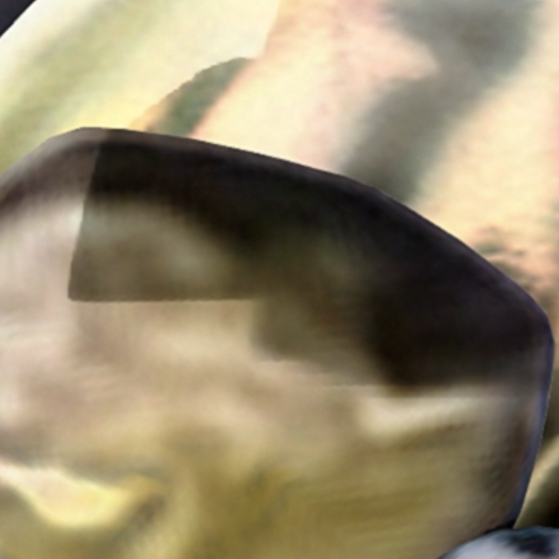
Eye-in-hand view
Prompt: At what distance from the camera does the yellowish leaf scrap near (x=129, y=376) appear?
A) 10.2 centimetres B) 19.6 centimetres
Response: A) 10.2 centimetres

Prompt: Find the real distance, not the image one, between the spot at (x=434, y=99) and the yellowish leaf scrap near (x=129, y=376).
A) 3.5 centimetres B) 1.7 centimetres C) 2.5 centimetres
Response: A) 3.5 centimetres

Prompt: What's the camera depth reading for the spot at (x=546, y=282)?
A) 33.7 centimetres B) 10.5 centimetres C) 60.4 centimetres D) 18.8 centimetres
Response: B) 10.5 centimetres

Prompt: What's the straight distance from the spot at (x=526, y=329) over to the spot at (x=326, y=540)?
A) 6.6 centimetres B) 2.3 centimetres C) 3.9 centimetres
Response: B) 2.3 centimetres

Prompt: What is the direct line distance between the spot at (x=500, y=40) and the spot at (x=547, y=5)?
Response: 0.5 centimetres

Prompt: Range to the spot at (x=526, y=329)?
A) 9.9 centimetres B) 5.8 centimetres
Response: A) 9.9 centimetres

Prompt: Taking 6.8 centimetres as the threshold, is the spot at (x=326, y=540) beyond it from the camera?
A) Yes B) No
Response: A) Yes

